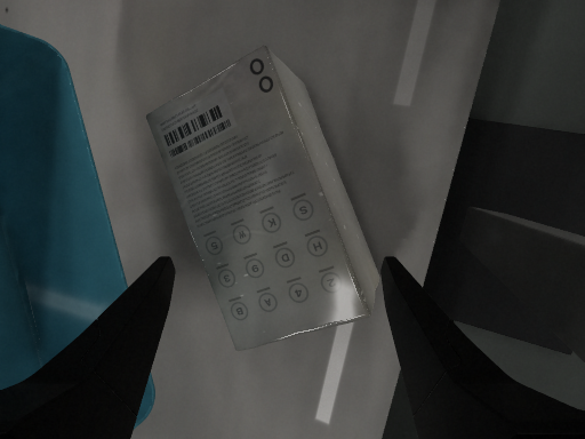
### Which is the more distant of point (339, 382) and the white box at (240, 225)? Use a full sentence.
In terms of distance to the camera, between point (339, 382) and the white box at (240, 225) the larger belongs to point (339, 382).

### What distance separates point (30, 437) from the camera? Use a full sentence.
Seen from the camera, point (30, 437) lies at a depth of 7.1 cm.

### please estimate depth for point (94, 378)
Use a full sentence.
Point (94, 378) is at a depth of 9.1 cm.

### is point (215, 220) further away than 30 cm from cam
no

### Please compute the straight-line distance between point (339, 382) and point (94, 253). Use a full sentence.
A string stretched from point (339, 382) to point (94, 253) would measure 21.8 cm.

### How far back from the lens is point (547, 29)? Use a full sentence.
Point (547, 29) sits 83.5 cm from the camera.

### Let me check the distance from the white box at (240, 225) to point (547, 29). Use a full sentence.
The vector from the white box at (240, 225) to point (547, 29) has a length of 104.3 cm.

### I want to know how far point (223, 105) is from the camera. Use a full sentence.
The estimated depth of point (223, 105) from the camera is 20.1 cm.

